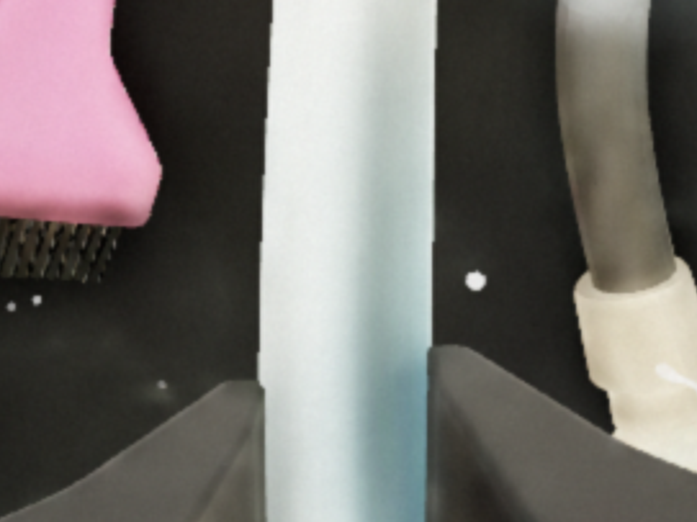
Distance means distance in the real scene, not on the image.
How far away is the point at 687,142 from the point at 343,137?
24.1 centimetres

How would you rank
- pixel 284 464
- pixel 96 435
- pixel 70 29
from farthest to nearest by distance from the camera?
pixel 96 435 > pixel 70 29 > pixel 284 464

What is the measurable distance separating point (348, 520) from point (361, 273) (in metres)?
0.017

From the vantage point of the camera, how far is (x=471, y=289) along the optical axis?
0.345 m

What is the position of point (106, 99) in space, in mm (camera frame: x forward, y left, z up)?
(307, 44, 29)

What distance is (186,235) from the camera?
0.339 meters

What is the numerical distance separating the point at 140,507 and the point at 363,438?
0.034m

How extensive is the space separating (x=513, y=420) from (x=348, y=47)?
28 mm

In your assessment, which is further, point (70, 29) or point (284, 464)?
point (70, 29)

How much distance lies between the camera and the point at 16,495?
339 mm

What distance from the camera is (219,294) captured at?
0.343m

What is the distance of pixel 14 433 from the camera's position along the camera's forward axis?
0.338 meters

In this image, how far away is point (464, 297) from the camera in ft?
1.132

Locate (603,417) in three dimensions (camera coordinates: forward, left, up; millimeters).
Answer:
(346, -52, -32)

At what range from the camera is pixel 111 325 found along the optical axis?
0.340 m

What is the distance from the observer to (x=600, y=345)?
330 mm

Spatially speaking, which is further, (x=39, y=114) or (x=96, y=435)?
(x=96, y=435)

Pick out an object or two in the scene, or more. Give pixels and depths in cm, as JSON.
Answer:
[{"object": "pink dye brush", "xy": [68, 127], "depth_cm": 30.8}]
